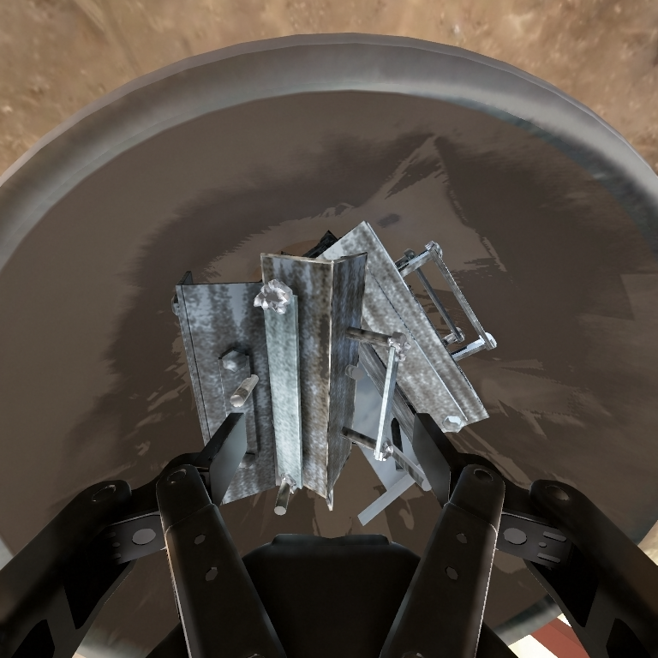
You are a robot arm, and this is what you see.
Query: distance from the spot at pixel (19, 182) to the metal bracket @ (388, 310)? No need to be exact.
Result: 0.16 m
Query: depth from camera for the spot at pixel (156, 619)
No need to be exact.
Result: 0.14 m
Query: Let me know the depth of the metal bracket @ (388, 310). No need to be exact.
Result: 0.16 m
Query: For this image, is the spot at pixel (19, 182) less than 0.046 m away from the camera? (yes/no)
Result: no
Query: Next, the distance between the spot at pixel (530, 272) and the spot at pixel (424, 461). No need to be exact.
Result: 0.12 m
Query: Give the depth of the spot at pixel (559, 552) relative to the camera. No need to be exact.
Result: 0.07 m
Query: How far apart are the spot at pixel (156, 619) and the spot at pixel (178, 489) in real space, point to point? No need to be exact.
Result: 0.14 m
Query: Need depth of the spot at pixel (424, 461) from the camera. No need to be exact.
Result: 0.11 m
